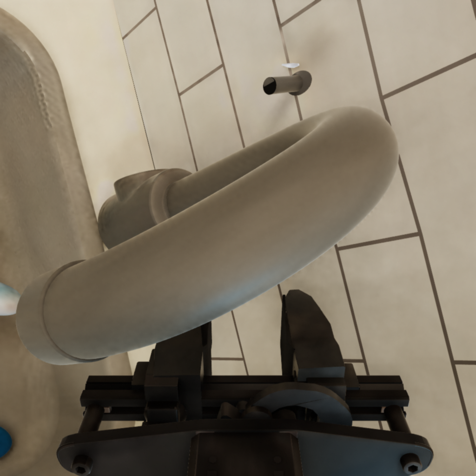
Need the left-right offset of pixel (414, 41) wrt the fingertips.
Right by 6.0 centimeters.
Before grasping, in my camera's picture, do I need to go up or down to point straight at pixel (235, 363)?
Down.
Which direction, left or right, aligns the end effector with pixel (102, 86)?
Left.
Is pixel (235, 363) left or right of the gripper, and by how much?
Left by 0.3 centimeters.
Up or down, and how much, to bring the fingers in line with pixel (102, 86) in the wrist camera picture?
Up by 7.1 centimeters.
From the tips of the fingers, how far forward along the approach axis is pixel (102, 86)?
~12.1 centimeters.
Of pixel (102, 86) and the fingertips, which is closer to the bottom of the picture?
The fingertips.
